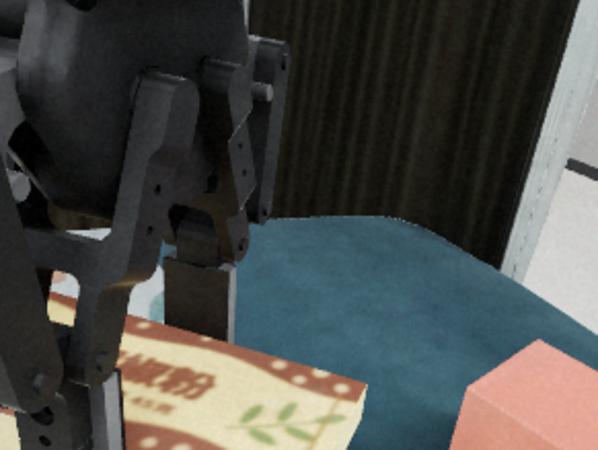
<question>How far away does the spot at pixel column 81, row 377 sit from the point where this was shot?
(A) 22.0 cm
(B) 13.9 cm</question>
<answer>(B)</answer>
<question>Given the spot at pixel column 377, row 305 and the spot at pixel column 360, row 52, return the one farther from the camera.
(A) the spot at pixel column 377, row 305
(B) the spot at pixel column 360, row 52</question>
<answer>(B)</answer>
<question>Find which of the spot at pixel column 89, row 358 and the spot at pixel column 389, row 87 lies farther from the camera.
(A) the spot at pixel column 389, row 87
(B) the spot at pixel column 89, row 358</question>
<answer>(A)</answer>
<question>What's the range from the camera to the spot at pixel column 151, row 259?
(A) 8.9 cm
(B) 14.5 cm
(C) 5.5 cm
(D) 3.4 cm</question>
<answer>(B)</answer>
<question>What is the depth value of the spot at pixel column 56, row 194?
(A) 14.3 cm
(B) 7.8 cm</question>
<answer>(A)</answer>
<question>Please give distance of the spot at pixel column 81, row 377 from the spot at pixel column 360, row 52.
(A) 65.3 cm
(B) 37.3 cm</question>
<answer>(A)</answer>
